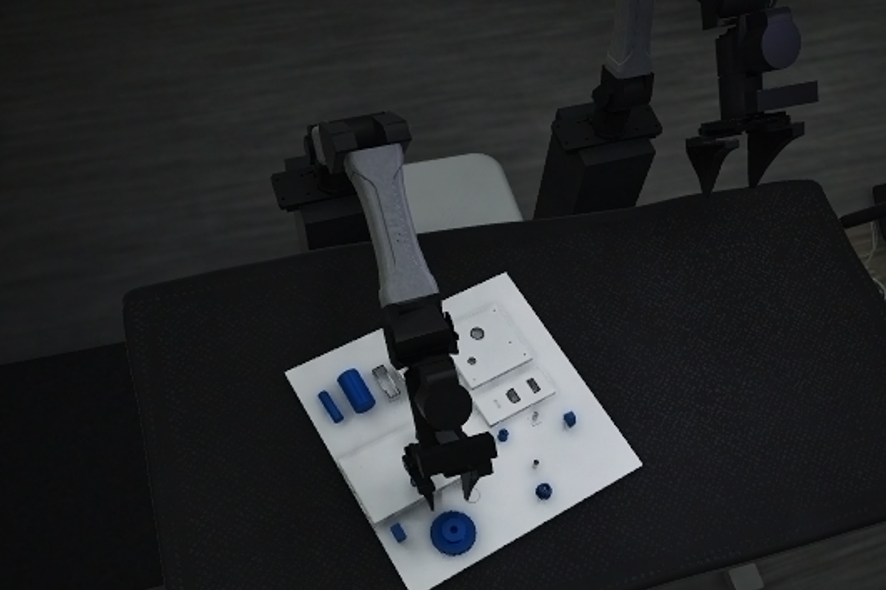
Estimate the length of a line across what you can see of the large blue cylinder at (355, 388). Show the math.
Actual size ~ 6.3 cm
Edges: (345, 371), (367, 409)
Size in the image = sqrt((367 - 345)**2 + (409 - 371)**2) = 44 px
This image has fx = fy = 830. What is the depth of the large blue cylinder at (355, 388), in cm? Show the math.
Depth = focal length * actual size / size in the image = 830 * 6.3 / 44 = 118.8 cm
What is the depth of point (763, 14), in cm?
100.1
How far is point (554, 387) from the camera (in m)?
1.26
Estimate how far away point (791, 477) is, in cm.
125.0
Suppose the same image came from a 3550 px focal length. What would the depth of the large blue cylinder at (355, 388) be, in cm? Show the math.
Depth = focal length * actual size / size in the image = 3550 * 6.3 / 44 = 508.3 cm
